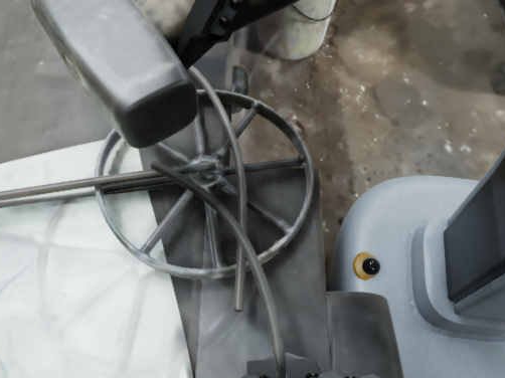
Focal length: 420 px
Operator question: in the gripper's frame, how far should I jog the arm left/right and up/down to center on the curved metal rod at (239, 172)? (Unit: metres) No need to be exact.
left by 0.02 and up by 0.11

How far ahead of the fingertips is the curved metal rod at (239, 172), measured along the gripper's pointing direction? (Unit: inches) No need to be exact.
3

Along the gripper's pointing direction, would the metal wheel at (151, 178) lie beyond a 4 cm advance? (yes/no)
Yes.

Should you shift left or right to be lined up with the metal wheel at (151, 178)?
left

